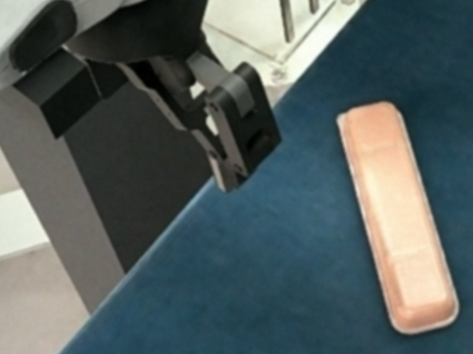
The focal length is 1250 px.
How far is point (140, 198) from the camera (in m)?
1.24
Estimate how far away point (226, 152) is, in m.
0.60
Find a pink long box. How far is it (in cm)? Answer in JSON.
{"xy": [395, 216], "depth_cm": 95.0}
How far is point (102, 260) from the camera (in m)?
1.31
